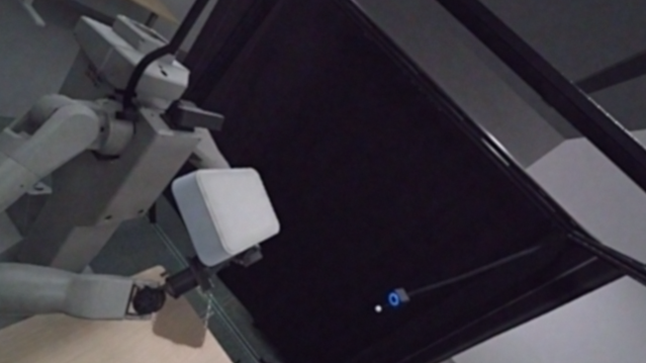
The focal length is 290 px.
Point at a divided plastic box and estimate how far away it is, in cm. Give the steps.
Location: (226, 222)
Edge pixels: (210, 169), (242, 250)
Span in the image = √((242 − 210)² + (250 − 169)²) = 87 px
Physical span ≈ 22.2 cm
Depth = focal length × physical span / span in the image = 290 × 22.2 / 87 = 74.0 cm
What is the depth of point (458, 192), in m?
1.62
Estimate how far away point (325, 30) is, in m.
1.79
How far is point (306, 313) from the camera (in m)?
2.11
